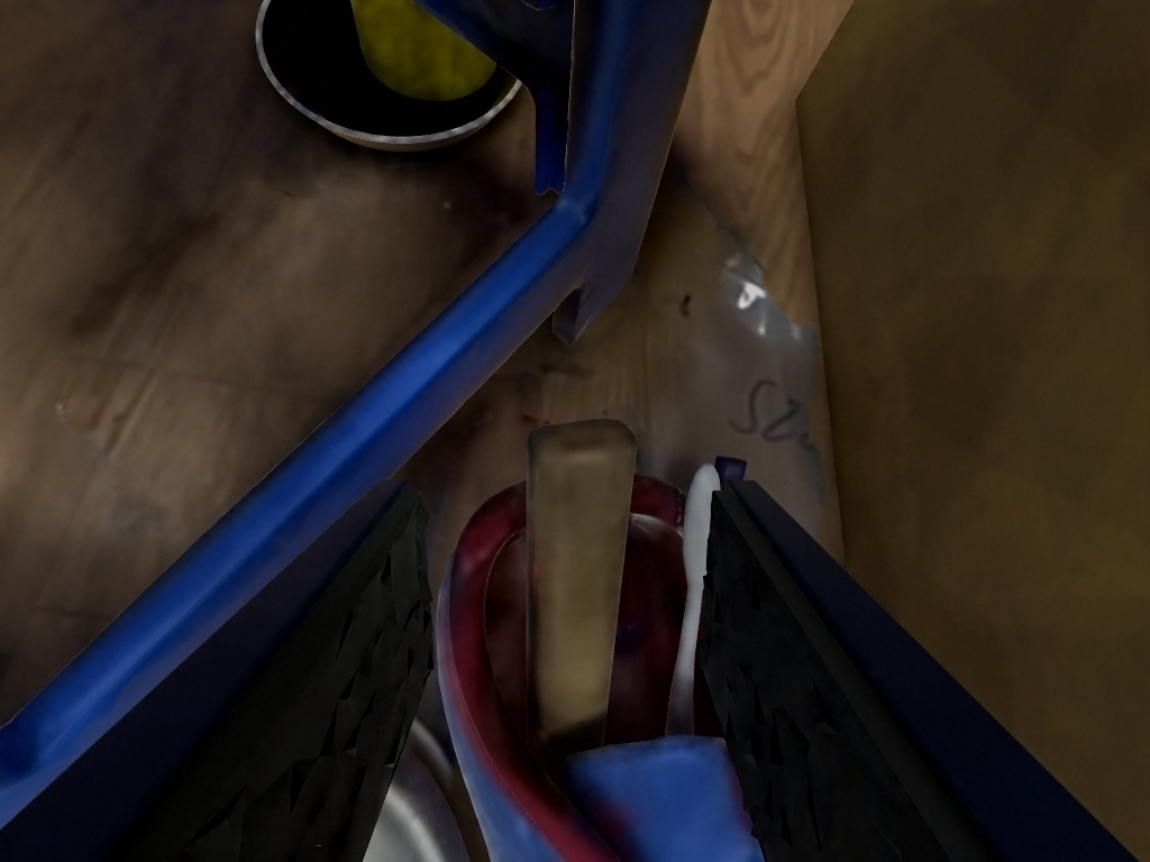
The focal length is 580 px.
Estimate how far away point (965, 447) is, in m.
0.162
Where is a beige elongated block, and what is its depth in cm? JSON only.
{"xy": [569, 488], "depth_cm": 11.0}
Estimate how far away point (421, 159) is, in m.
0.249
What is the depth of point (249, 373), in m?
0.210
